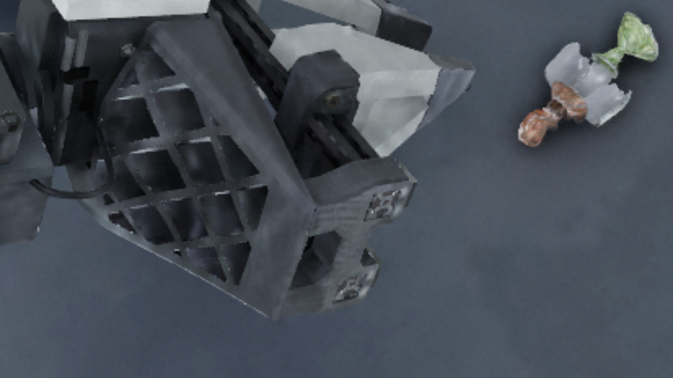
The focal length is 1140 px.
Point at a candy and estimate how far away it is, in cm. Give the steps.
Location: (576, 87)
Opposite edges: (526, 144), (646, 24)
Size in the image = √((646 - 526)² + (144 - 24)²) = 170 px
Actual size ≈ 7.5 cm
Distance from the camera = focal length × actual size / size in the image = 1140 × 7.5 / 170 = 50.3 cm
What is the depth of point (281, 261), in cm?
28.5
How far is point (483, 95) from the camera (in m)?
0.482
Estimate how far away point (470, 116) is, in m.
0.477
